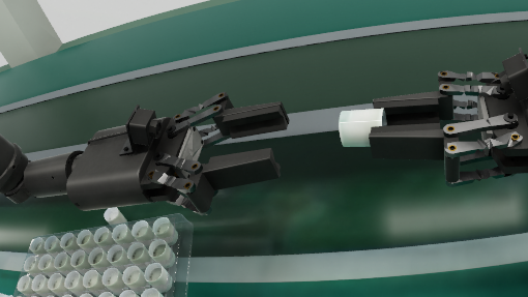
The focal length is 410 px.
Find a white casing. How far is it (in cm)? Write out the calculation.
Pixel: (358, 126)
Endpoints: (362, 109), (362, 146)
Size in pixels = 146 − 109 = 37 px
Physical size ≈ 2.9 cm
Depth = focal length × physical size ÷ size in pixels = 410 × 2.9 ÷ 37 = 32.1 cm
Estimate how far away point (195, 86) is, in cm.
91.9
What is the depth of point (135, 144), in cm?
36.5
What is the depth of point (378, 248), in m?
0.501
